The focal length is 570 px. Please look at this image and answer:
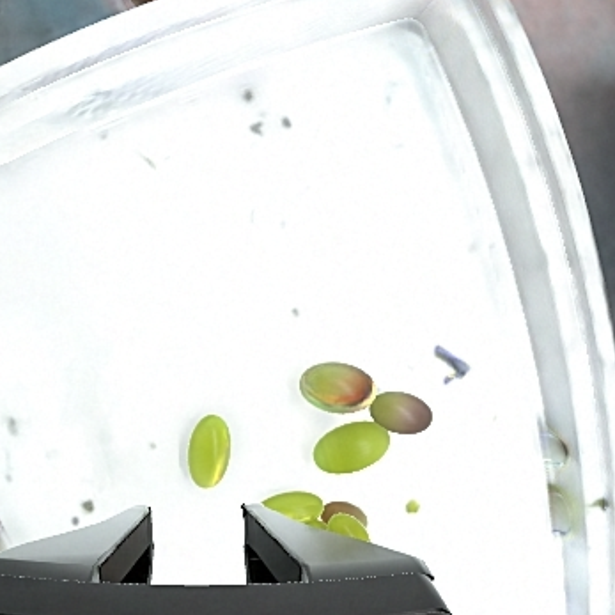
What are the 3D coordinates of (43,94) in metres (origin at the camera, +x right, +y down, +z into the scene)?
(-0.087, -0.074, 0.167)

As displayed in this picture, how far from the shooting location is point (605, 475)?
226mm

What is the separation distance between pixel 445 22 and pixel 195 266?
140 mm

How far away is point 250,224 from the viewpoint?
0.707 ft

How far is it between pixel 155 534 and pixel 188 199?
142mm

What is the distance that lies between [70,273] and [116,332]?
29 mm

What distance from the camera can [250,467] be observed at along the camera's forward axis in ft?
0.746

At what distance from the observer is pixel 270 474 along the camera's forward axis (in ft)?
0.753

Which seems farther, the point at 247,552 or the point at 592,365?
the point at 592,365

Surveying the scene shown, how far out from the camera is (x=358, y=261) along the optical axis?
225 mm

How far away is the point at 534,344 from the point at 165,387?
0.523 feet

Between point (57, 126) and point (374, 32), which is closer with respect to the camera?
point (57, 126)

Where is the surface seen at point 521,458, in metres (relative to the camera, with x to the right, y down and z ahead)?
(0.105, 0.070, 0.252)

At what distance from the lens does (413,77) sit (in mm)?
221

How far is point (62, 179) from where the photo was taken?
200 millimetres

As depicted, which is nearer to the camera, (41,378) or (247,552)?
(247,552)

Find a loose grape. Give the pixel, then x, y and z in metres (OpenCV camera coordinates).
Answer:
(210, 433), at (-0.036, 0.048, 0.209)

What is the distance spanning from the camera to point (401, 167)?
224 millimetres
